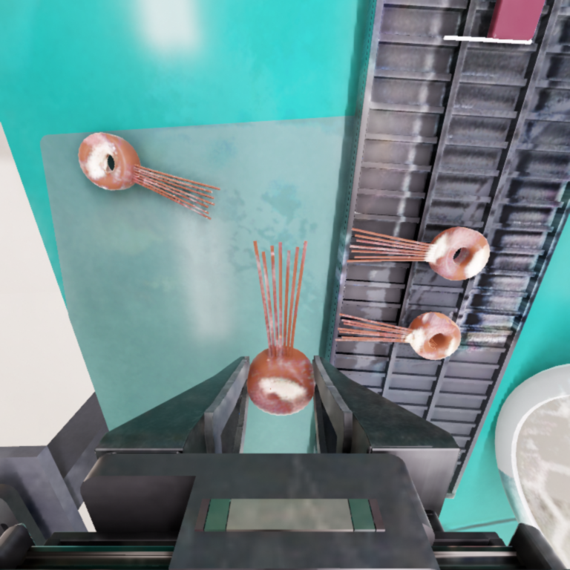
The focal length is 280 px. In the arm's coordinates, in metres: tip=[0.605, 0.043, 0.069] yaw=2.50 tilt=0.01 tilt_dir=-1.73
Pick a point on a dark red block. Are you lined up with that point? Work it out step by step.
Dark red block: at (513, 24)
Going straight down, the gripper lands at: (282, 300)
Offset right in the picture: about 0.116 m
Offset up in the picture: about 0.161 m
Picture right, in the arm's axes = (cos(yaw), sin(yaw)) = (cos(2.50), sin(2.50)) = (-0.801, 0.598)
Picture up, in the arm's axes = (-sin(yaw), cos(yaw)) = (-0.598, -0.801)
Move = offset right * picture right + offset up * picture up = 0.116 * (-0.801, 0.598) + 0.161 * (-0.598, -0.801) = (-0.189, -0.060) m
New position = tip + move = (0.605, 0.043) + (-0.189, -0.060) = (0.416, -0.017) m
Distance to move = sqrt((-0.189)^2 + (-0.060)^2) = 0.198 m
Lined up (within 0.02 m)? 0.198 >= 0.02, so no
